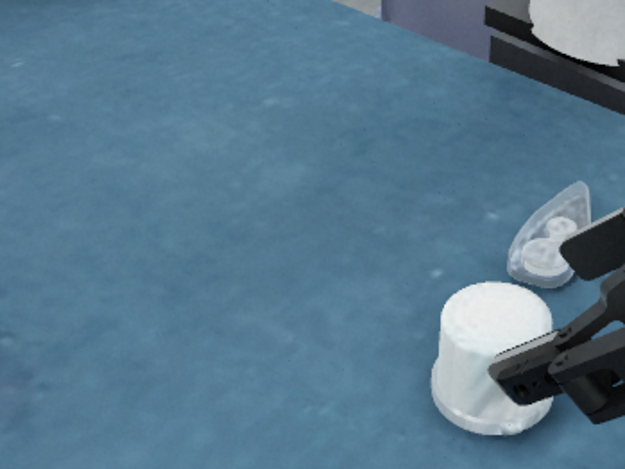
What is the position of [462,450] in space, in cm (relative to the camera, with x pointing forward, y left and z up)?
(40.7, -6.5, -9.3)

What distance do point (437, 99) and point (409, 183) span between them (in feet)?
0.33

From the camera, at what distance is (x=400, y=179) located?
1.874 feet

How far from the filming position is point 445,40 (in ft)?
3.10

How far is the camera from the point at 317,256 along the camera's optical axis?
0.52m

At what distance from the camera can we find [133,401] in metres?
0.45

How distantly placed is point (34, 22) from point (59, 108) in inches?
5.55

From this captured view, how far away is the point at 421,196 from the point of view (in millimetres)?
557

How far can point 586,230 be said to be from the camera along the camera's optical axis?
40.3 cm

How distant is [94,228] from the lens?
555mm

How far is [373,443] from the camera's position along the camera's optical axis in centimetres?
41.4

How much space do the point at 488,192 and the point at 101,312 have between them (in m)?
0.23

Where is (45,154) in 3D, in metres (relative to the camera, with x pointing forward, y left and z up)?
(0.620, 0.163, 0.049)

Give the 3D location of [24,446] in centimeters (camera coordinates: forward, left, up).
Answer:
(43.2, 12.4, -9.2)

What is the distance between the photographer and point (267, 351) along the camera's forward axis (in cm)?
46.5
